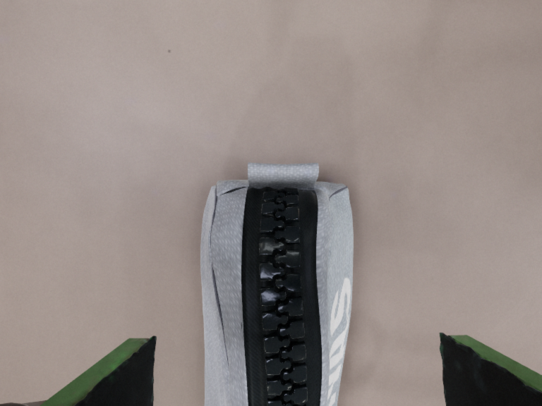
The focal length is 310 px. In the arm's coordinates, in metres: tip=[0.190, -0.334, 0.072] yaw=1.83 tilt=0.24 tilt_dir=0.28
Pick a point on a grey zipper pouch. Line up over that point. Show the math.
Grey zipper pouch: pixel (292, 244)
Going straight down, the gripper lands at: (291, 336)
Gap right in the image ≈ 0.000 m
Gap up in the image ≈ 0.032 m
Image right, in the arm's axes = (cos(yaw), sin(yaw)) = (cos(1.83), sin(1.83)) = (-0.256, 0.967)
Image up, in the arm's axes = (-sin(yaw), cos(yaw)) = (-0.967, -0.256)
Move = gap right × image right + gap up × image up = 0.000 × (-0.256, 0.967) + 0.032 × (-0.967, -0.256) = (-0.031, -0.008) m
Goal = tip + move = (0.190, -0.334) + (-0.031, -0.008) = (0.159, -0.342) m
Length of the move = √((-0.031)² + (-0.008)²) = 0.032 m
Lined up to begin with (within 0.02 m)? 0.032 ≥ 0.02, so no
